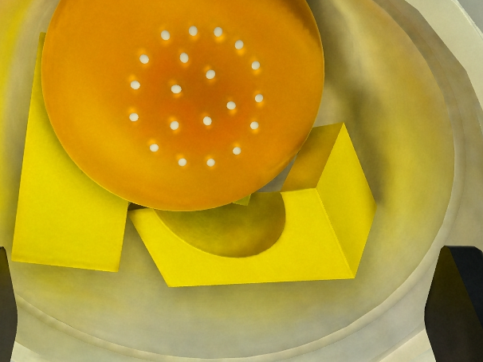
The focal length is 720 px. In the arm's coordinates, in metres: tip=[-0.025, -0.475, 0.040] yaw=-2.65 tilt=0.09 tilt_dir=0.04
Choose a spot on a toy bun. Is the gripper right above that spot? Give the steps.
Toy bun: at (160, 37)
Spot straight below the gripper: (230, 121)
Offset right in the picture: about -0.017 m
Offset up in the picture: about 0.021 m
Picture right, in the arm's axes = (cos(yaw), sin(yaw)) = (cos(-2.65), sin(-2.65)) = (-0.882, -0.472)
Picture up, in the arm's axes = (-sin(yaw), cos(yaw)) = (0.472, -0.882)
Move = offset right * picture right + offset up * picture up = -0.017 * (-0.882, -0.472) + 0.021 * (0.472, -0.882) = (0.025, -0.010) m
Goal = tip + move = (-0.025, -0.475) + (0.025, -0.010) = (0.000, -0.485) m
Distance to move = sqrt(0.025^2 + (-0.010)^2) = 0.027 m
Lined up (within 0.02 m)? 0.027 >= 0.02, so no
